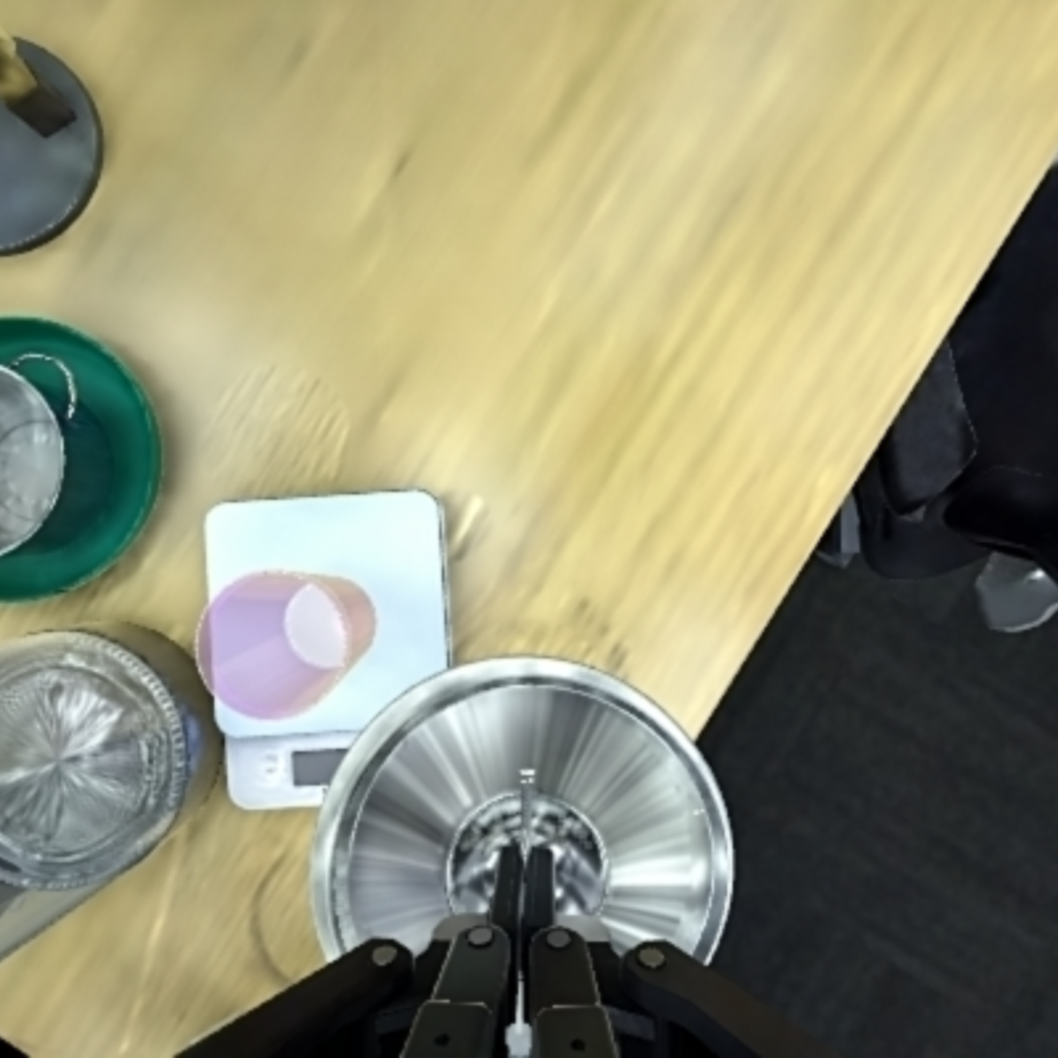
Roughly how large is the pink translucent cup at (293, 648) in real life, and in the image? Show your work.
Actual size ≈ 8.3 cm
Opposite edges: (227, 582), (333, 687)
Size in the image = √((333 − 227)² + (687 − 582)²) = 149 px
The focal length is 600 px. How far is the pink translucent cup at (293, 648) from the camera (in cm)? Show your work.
Depth = focal length × actual size / size in the image = 600 × 8.3 / 149 = 33.4 cm
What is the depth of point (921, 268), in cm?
40.8
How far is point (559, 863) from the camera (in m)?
0.177
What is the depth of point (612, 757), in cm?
17.6
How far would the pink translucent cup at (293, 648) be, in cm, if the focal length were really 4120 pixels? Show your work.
Depth = focal length × actual size / size in the image = 4120 × 8.3 / 149 = 229.5 cm
